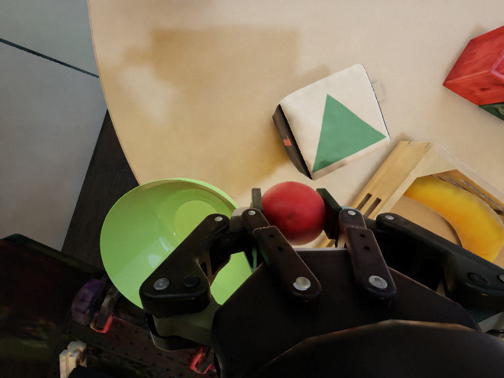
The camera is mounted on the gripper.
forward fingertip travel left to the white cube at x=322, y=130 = 1.5 inches
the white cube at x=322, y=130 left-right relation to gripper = right
